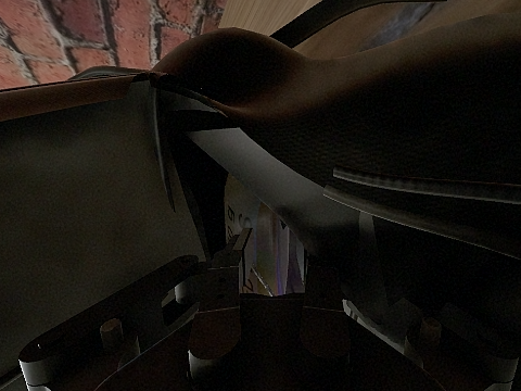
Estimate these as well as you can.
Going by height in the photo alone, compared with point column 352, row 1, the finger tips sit lower.
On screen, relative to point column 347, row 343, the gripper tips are higher.
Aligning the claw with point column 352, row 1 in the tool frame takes 45 mm right and 147 mm up.
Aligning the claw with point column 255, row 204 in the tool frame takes 16 mm left and 20 mm up.
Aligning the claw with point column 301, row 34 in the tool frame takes 18 mm right and 140 mm up.
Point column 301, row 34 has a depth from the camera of 148 mm.
